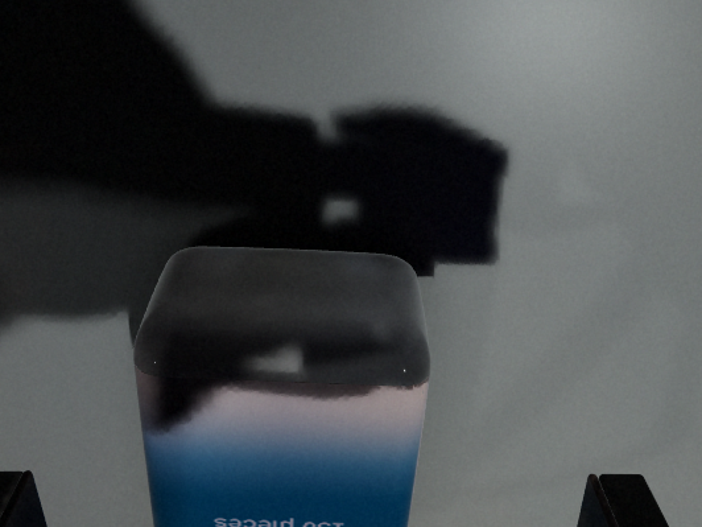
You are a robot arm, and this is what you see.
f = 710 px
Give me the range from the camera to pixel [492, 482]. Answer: The distance between the lens and pixel [492, 482] is 20.3 centimetres.
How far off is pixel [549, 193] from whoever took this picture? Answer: The estimated depth of pixel [549, 193] from the camera is 15.7 centimetres.
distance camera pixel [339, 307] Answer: Seen from the camera, pixel [339, 307] lies at a depth of 13.8 centimetres.
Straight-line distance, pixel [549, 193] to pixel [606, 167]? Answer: The actual distance between pixel [549, 193] and pixel [606, 167] is close to 1.3 centimetres.
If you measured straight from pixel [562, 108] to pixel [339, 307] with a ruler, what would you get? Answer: The distance separating pixel [562, 108] and pixel [339, 307] is roughly 6.2 centimetres.
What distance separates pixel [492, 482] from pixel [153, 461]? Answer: Taking depth into account, pixel [492, 482] and pixel [153, 461] are 10.1 centimetres apart.
